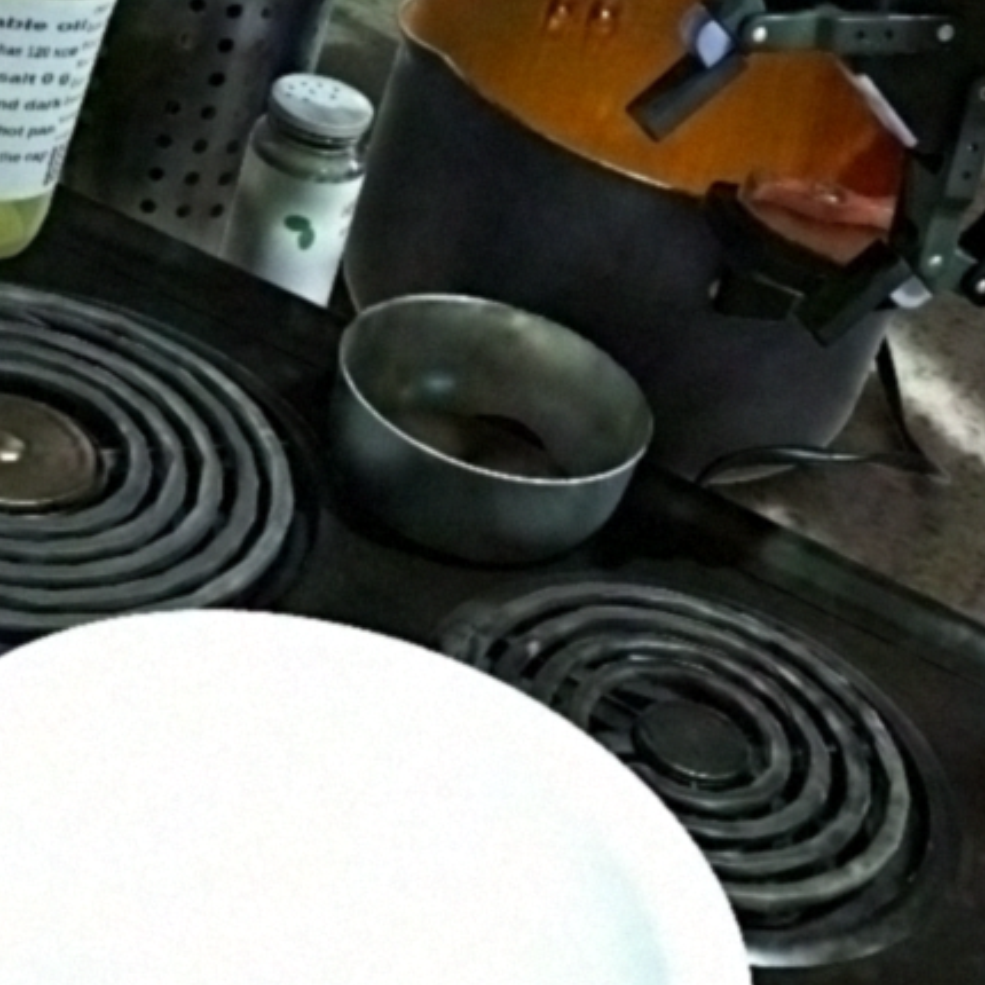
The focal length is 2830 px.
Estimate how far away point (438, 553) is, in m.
0.94
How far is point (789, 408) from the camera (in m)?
1.09
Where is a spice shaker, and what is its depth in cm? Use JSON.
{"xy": [312, 150], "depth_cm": 105.7}
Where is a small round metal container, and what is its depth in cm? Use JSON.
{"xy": [395, 402], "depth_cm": 100.5}
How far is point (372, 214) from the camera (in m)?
1.11
